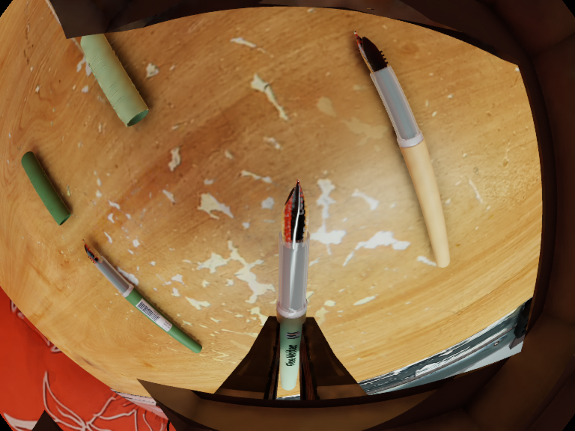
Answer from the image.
Question: What's the distance to the dark green pen cap at pixel (57, 204) from the camera position?
Answer: 10.7 centimeters

Question: Measure the light green pen cap at pixel (111, 68) to the dark green pen cap at pixel (57, 204), straight line.
Answer: 10.1 centimeters

Question: Checking: how far is the spot at pixel (469, 399) from my camera right now?
Answer: 1.0 centimeters

